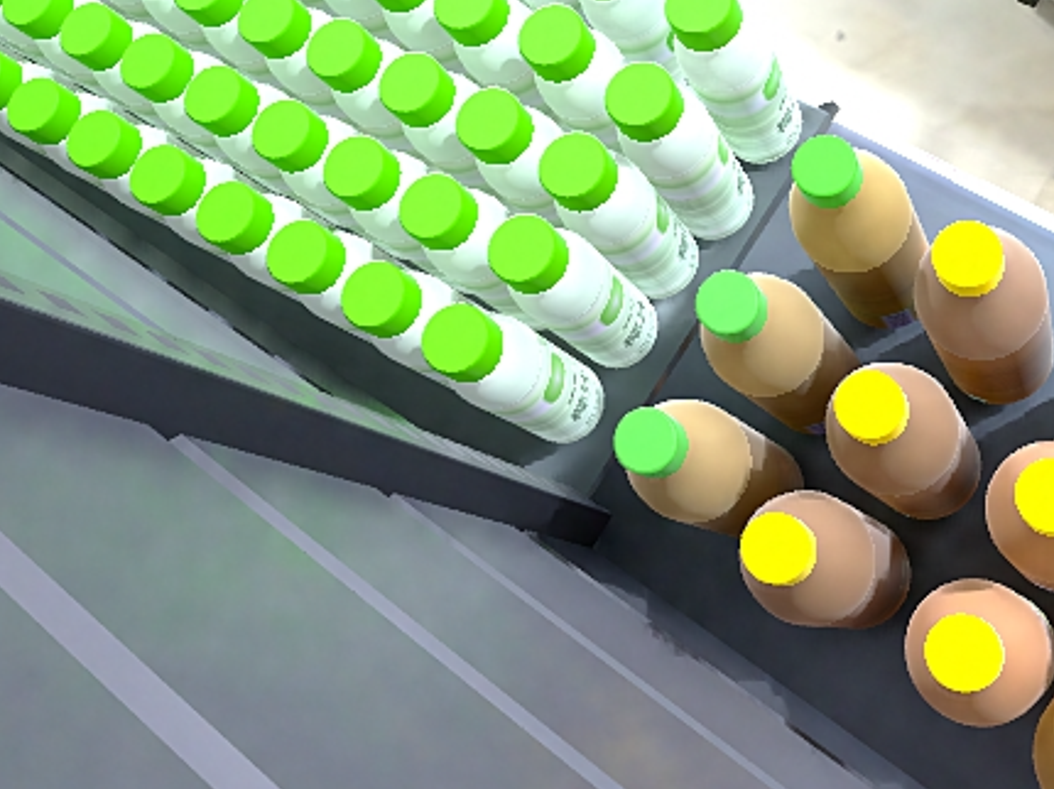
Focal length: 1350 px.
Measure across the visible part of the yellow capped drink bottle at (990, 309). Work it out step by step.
Actual span ≈ 6.4 cm
Edges: (929, 340), (1046, 282)
Span in pixels = sqrt((1046 - 929)^2 + (340 - 282)^2) = 131 px
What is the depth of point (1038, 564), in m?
0.58
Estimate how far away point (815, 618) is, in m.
0.61
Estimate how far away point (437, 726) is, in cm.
31.7
